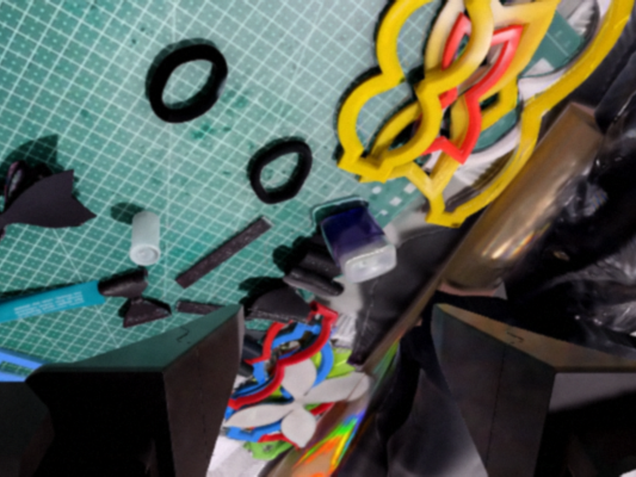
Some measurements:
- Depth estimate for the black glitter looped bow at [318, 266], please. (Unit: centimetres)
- 39.6 centimetres or so.
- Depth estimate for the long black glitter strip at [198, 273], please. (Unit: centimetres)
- 39.1 centimetres or so.
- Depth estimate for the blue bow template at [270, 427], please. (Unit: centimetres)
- 54.4 centimetres or so.
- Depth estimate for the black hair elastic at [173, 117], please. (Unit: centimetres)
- 29.7 centimetres or so.
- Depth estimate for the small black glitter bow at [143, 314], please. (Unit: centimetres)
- 39.9 centimetres or so.
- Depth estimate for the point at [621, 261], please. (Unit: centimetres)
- 33.5 centimetres or so.
